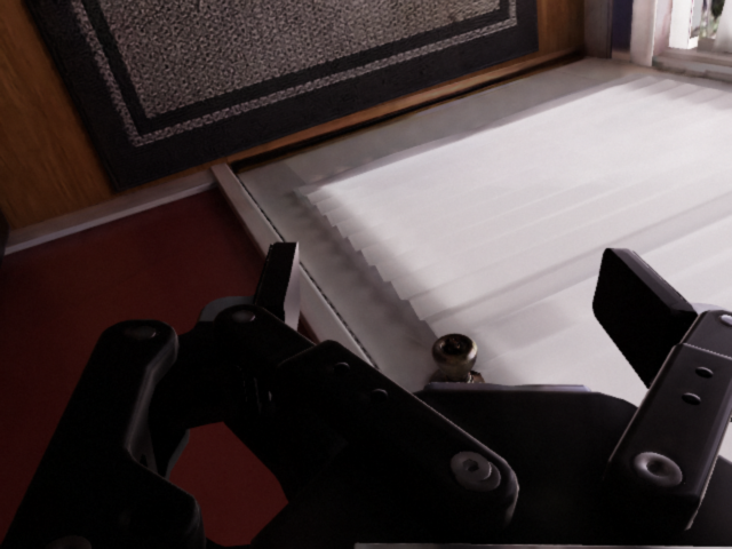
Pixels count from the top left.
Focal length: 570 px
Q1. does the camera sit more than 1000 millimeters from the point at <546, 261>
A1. no

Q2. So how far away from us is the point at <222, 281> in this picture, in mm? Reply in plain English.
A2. Relative to the camera, the point at <222, 281> sits at a depth of 902 millimeters.

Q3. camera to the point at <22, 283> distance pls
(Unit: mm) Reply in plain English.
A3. Along the camera's viewing axis, the point at <22, 283> is 1022 millimeters out.

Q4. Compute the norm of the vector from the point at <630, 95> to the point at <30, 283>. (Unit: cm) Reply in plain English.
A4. Measured point to point, the point at <630, 95> and the point at <30, 283> are 126.2 centimeters apart.

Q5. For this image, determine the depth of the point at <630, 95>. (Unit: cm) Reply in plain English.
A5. In this image, the depth of the point at <630, 95> is roughly 123.5 centimeters.

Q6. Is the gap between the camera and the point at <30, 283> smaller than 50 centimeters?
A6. no

